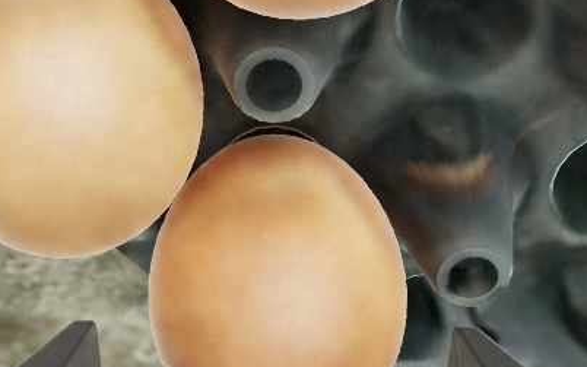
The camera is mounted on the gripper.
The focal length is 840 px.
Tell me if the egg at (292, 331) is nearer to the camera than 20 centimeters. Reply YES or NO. YES
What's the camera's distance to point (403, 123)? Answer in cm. 14.9 centimeters.
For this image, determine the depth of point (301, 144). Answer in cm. The camera is 13.5 centimeters from point (301, 144).
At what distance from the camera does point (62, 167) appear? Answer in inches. 3.8 inches.
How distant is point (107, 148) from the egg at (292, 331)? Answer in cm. My estimate is 3.4 centimeters.
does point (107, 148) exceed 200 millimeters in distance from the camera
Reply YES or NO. NO
